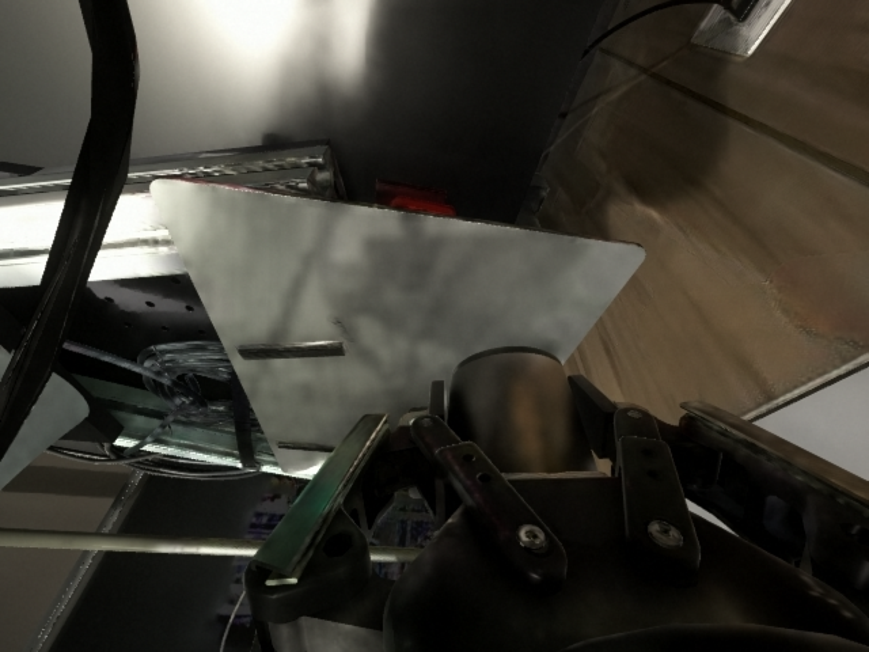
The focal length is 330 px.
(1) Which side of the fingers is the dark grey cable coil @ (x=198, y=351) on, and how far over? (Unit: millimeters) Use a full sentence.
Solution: With respect to the gripper tips, the lateral displacement of the dark grey cable coil @ (x=198, y=351) is 218 mm left.
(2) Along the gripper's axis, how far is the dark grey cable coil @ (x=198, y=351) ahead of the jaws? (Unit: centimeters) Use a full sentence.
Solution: Depth-wise, along the approach, the dark grey cable coil @ (x=198, y=351) lies in front of the fingers by 7.9 cm.
